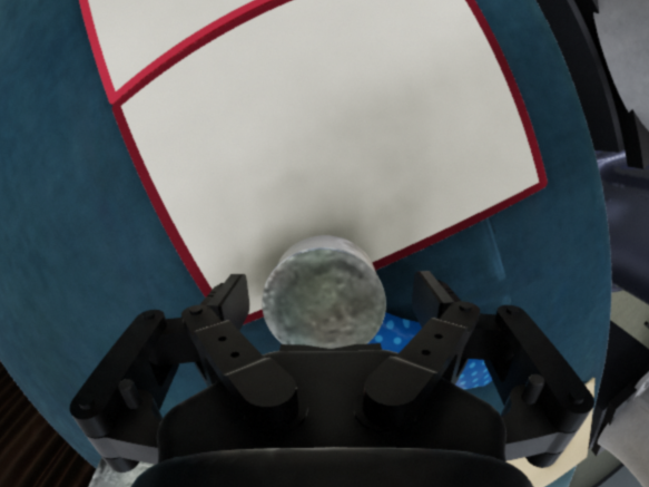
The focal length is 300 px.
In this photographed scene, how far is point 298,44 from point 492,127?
0.370 feet

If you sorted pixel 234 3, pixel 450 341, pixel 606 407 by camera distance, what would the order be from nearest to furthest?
1. pixel 450 341
2. pixel 234 3
3. pixel 606 407

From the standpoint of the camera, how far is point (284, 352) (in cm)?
8.3

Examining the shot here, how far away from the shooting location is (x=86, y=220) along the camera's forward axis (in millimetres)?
155

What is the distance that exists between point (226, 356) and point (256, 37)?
145 mm

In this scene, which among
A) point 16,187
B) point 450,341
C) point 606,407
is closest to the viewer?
point 450,341

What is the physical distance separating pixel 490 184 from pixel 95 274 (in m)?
0.264

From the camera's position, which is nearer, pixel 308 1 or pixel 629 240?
pixel 308 1

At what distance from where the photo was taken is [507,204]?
149mm

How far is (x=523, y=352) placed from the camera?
7.2cm

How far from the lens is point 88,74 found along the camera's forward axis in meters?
0.127

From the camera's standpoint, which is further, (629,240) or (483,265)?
(629,240)

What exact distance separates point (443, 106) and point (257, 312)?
0.508 ft

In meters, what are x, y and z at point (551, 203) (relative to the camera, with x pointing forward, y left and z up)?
(0.152, -0.148, 0.025)

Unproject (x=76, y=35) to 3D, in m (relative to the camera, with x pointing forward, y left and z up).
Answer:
(0.116, 0.175, 0.143)

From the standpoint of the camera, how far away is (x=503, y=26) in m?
0.120

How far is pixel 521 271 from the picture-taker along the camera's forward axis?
0.542 feet

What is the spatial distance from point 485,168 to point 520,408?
0.413 feet

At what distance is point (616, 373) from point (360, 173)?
50.1 cm

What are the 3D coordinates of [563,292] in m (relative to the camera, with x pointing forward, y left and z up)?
(0.171, -0.181, -0.038)

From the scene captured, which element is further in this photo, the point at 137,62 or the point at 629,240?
the point at 629,240

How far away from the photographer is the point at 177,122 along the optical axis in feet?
0.447

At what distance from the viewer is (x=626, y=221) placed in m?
0.244
